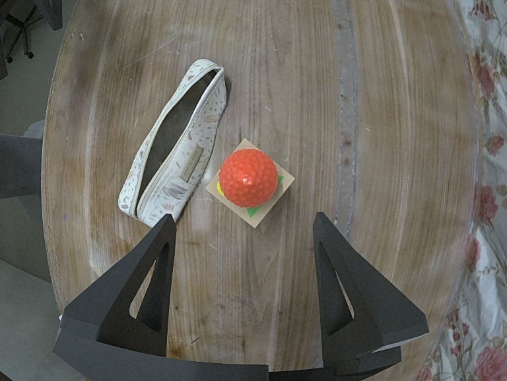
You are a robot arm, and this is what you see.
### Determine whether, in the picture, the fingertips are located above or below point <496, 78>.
In the picture, the fingertips are below point <496, 78>.

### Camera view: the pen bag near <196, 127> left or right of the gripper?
The answer is left.

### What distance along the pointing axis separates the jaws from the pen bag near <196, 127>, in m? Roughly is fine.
0.14 m.

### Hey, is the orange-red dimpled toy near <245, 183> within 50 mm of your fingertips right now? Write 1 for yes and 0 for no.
1

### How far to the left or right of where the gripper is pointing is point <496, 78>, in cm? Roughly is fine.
Should be 39 cm to the right.

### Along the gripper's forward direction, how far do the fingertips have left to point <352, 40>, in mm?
About 262 mm, forward only.

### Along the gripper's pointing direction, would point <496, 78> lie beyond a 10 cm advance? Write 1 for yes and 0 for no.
1

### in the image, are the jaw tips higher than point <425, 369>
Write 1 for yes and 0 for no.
1.

